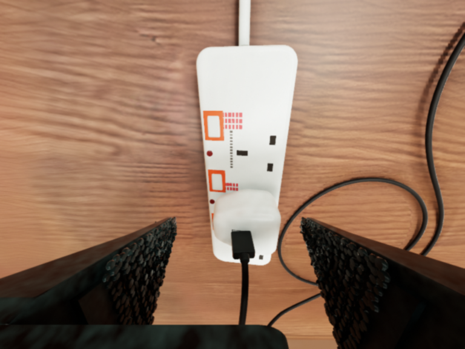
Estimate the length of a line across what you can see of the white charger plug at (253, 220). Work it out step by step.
Actual span ≈ 4.9 cm
Edges: (213, 215), (280, 225)
Apparent span = √((280 − 213)² + (225 − 215)²) = 68 px
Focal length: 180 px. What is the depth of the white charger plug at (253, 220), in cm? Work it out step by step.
Distance = focal length × actual span ÷ apparent span = 180 × 4.9 ÷ 68 = 13.0 cm
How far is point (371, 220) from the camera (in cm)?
21.2
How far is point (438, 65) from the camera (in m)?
0.138
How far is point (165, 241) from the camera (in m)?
0.099
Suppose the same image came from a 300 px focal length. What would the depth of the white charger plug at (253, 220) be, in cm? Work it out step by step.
Distance = focal length × actual span ÷ apparent span = 300 × 4.9 ÷ 68 = 21.6 cm
